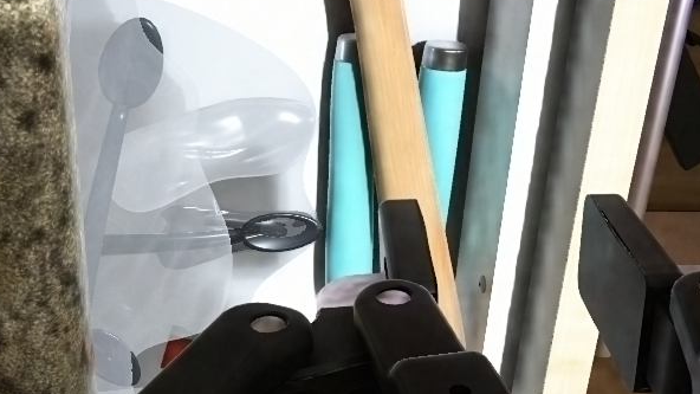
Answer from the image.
How far does the camera sit from the spot at (32,166), in centimeters?
Answer:
About 23.5cm.
Quick one: depth of the spot at (504,369), in centimeters?
Answer:
About 37.0cm.
Estimate depth: the spot at (432,387). Measure in centimeters.
Answer:
About 9.5cm.
What's the z-distance of the spot at (5,228) from the camera, in centimeters?
Answer:
About 24.0cm.
Give me the depth of the spot at (1,79). Measure in centimeters.
Answer:
About 22.3cm.
What distance is the spot at (511,309) from the camera at, in centimeters?
Answer:
About 35.8cm.
What's the distance between the spot at (511,309) and the spot at (5,228), in centimeters?
Answer:
About 20.8cm.
So how far away from us is the spot at (622,219) in this picture, in centimeters?
Answer:
About 15.2cm.
